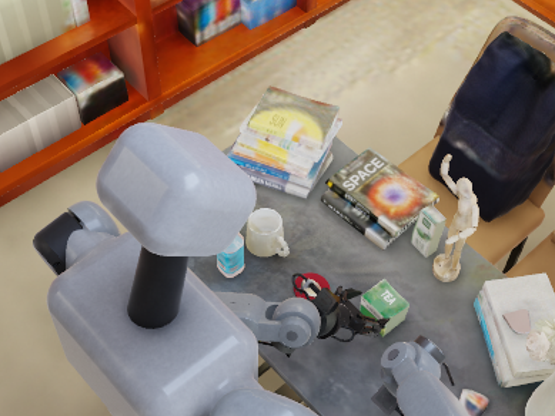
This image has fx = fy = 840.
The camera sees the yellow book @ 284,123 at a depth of 7.0 ft.
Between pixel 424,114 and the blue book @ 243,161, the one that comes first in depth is the blue book @ 243,161.
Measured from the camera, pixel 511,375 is 5.8 ft away.
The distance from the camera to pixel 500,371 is 5.9 ft.
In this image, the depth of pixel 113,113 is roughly 10.5 ft.
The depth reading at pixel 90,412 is 8.4 ft.
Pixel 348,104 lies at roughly 11.2 ft from the camera.
